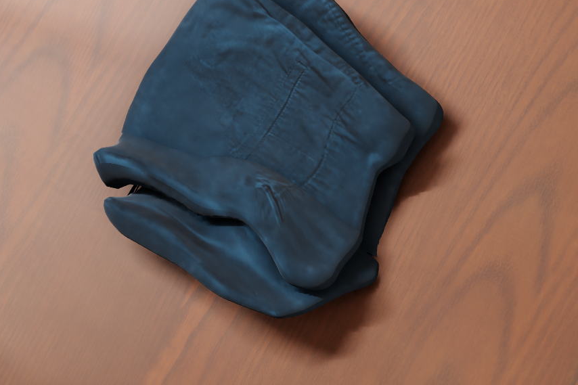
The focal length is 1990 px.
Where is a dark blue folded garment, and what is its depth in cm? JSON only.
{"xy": [269, 136], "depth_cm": 179.1}
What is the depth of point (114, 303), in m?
1.82
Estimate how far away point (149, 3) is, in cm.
189.0
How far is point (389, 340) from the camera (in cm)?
178.2
